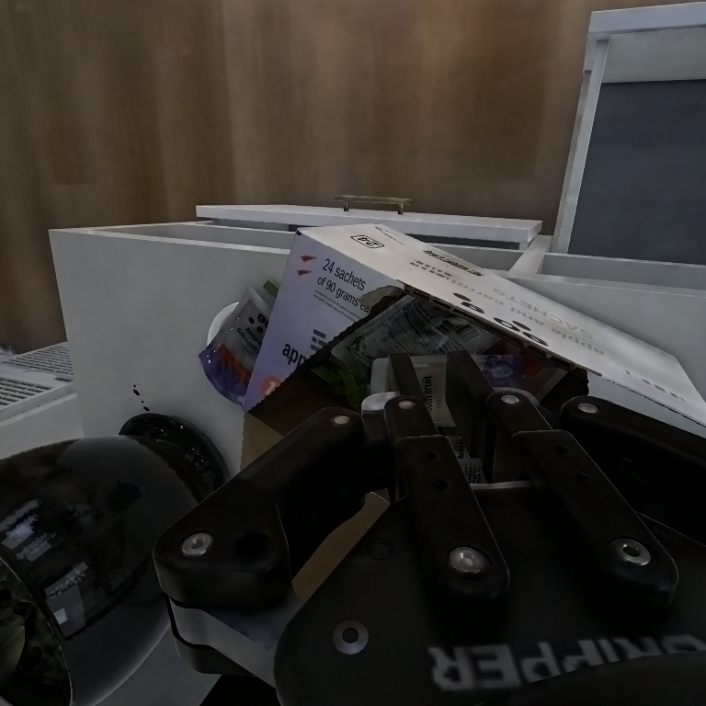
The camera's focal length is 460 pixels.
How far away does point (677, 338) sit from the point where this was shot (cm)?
Somewhere near 32.4 cm.
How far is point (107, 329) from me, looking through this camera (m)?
The camera is 0.566 m from point (107, 329).
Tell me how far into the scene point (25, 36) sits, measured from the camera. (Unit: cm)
124.0 cm from the camera.
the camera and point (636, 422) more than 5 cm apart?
yep
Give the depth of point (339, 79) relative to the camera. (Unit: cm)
Point (339, 79) sits about 93.9 cm away.
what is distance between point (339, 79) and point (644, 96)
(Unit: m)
Somewhere around 0.561 m.
